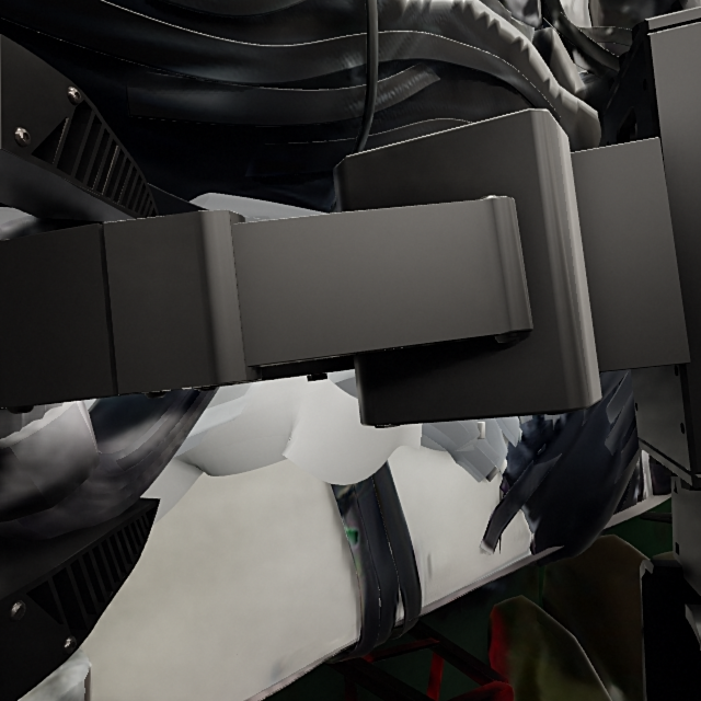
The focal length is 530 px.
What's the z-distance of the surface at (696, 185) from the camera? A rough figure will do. Approximately 11 cm.
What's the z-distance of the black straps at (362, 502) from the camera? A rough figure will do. Approximately 45 cm.
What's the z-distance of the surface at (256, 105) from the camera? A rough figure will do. Approximately 29 cm.
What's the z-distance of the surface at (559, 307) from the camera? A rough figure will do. Approximately 9 cm.
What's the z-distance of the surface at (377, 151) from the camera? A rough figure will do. Approximately 10 cm.
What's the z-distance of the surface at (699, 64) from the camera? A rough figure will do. Approximately 10 cm.
